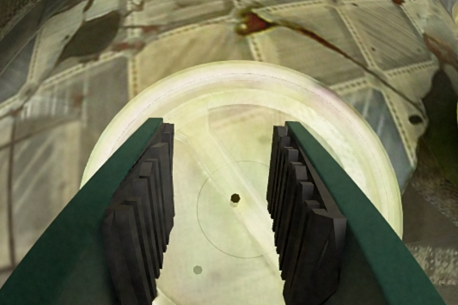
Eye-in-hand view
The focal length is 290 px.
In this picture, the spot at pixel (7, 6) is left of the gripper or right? left
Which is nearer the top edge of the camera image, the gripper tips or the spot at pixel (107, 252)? the gripper tips
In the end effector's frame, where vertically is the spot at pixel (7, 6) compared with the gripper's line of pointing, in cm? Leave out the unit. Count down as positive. -6.5
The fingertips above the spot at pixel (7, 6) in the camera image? no
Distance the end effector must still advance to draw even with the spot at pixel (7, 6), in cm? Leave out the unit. 6.3
